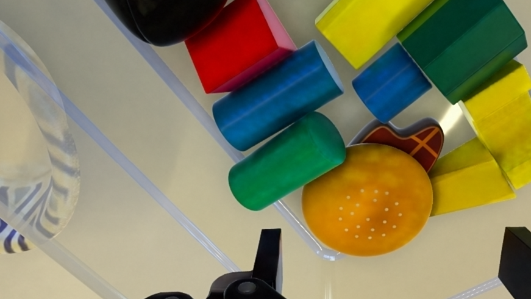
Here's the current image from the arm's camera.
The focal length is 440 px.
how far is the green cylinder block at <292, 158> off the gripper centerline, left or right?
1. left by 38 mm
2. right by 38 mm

1

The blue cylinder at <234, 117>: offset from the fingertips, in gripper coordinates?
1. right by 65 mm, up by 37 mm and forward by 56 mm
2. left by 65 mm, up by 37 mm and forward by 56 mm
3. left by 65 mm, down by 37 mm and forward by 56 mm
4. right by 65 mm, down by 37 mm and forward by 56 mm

2

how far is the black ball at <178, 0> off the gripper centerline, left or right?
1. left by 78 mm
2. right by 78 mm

1

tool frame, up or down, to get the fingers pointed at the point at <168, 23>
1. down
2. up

2

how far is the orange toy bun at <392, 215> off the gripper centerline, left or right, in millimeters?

Right by 15 mm.

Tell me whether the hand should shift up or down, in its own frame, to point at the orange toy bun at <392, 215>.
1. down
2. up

1

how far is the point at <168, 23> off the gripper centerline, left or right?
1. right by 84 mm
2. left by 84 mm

2

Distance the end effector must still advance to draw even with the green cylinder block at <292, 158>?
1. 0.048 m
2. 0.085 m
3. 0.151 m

1

